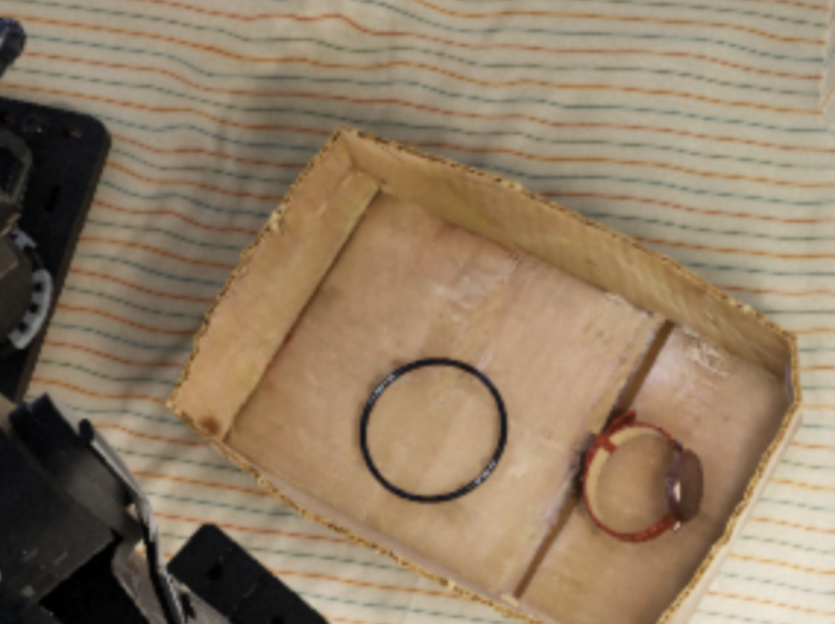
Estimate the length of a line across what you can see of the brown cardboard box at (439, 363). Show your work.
Real size ≈ 26.0 cm
Endpoints: (240, 264), (748, 518)
Size in pixels = √((748 - 240)² + (518 - 264)²) = 568 px
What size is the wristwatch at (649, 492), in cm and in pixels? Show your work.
Real size ≈ 5.7 cm
Endpoints: (594, 438), (682, 525)
Size in pixels = √((682 - 594)² + (525 - 438)²) = 124 px
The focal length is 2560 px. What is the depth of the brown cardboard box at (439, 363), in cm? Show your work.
Distance = focal length · real size / size in pixels = 2560 · 26.0 / 568 = 117.2 cm
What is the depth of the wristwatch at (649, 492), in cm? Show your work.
Distance = focal length · real size / size in pixels = 2560 · 5.7 / 124 = 117.7 cm
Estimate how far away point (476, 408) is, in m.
1.192
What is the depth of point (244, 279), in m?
1.166
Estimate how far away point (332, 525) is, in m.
1.123
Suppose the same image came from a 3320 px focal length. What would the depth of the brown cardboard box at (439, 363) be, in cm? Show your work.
Distance = focal length · real size / size in pixels = 3320 · 26.0 / 568 = 152.0 cm
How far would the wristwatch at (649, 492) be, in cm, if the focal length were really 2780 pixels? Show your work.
Distance = focal length · real size / size in pixels = 2780 · 5.7 / 124 = 127.8 cm
